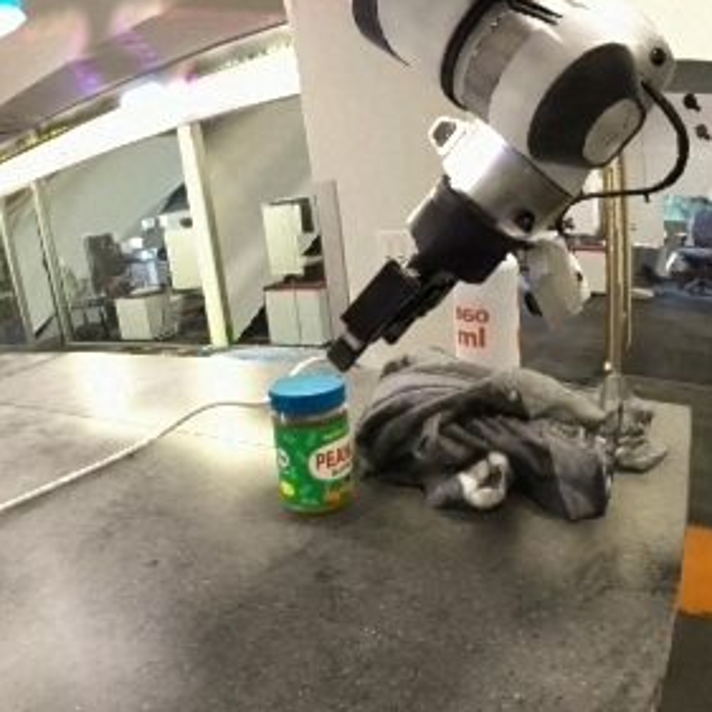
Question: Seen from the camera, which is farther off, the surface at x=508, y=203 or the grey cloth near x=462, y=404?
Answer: grey cloth near x=462, y=404

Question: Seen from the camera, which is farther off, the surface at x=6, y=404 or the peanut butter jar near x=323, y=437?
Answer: surface at x=6, y=404

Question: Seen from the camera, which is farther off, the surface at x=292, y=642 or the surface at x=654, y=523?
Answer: surface at x=654, y=523

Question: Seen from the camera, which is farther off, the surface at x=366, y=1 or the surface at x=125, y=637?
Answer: surface at x=125, y=637

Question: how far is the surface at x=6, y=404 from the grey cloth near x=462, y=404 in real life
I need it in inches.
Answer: 38.2

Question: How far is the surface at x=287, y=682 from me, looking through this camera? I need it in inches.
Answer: 14.1

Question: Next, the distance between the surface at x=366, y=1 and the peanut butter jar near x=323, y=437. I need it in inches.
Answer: 14.4

